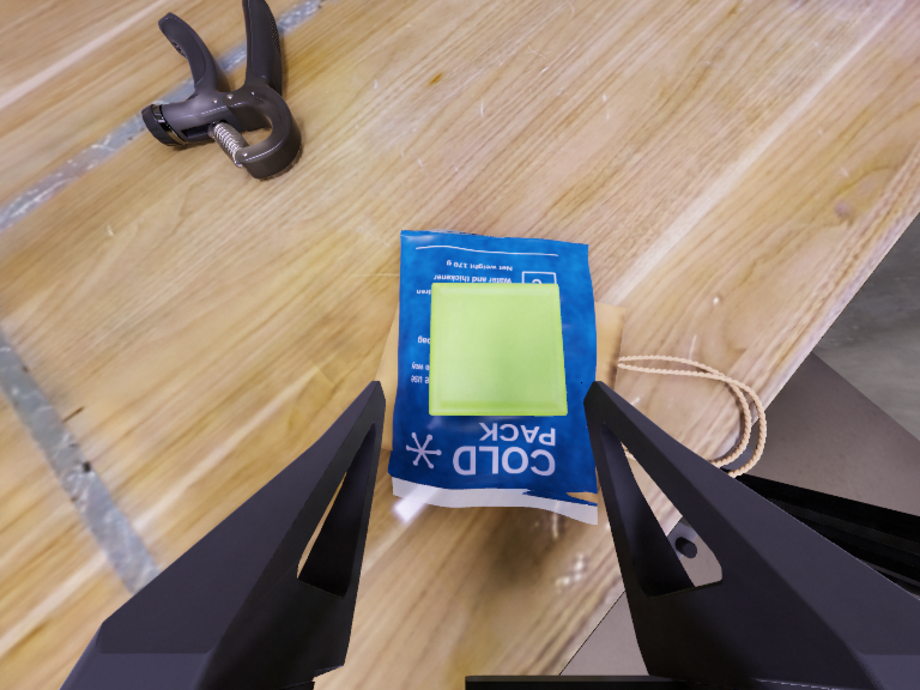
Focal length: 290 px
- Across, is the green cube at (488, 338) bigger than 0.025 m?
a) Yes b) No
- a) Yes
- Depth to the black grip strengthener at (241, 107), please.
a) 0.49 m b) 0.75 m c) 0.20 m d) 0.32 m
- c) 0.20 m
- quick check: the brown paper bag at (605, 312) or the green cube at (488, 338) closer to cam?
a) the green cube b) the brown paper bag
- a) the green cube
